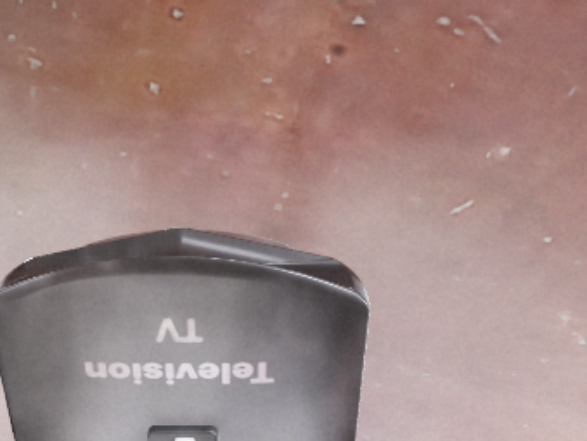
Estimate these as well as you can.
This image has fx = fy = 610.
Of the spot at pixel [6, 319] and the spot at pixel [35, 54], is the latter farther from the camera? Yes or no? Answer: Yes.
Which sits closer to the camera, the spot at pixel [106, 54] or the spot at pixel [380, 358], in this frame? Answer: The spot at pixel [106, 54].
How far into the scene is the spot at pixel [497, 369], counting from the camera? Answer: About 0.16 meters.
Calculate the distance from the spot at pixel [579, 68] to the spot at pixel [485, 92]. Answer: About 0.02 meters.
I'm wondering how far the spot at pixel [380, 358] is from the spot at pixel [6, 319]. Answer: About 0.10 meters.
